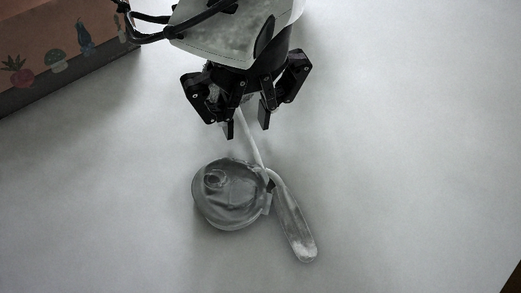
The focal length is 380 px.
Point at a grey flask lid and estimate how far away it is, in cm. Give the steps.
Position in the image: (222, 205)
Opposite edges: (198, 208), (267, 174)
Size in pixels = sqrt((267 - 198)^2 + (208 - 174)^2) = 77 px
True size ≈ 8.4 cm
Distance from the camera = focal length * true size / size in pixels = 380 * 8.4 / 77 = 41.5 cm
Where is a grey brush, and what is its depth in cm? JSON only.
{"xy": [292, 225], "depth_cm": 40.0}
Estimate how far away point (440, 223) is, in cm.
43.3
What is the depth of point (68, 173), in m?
0.446
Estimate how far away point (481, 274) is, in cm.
40.2
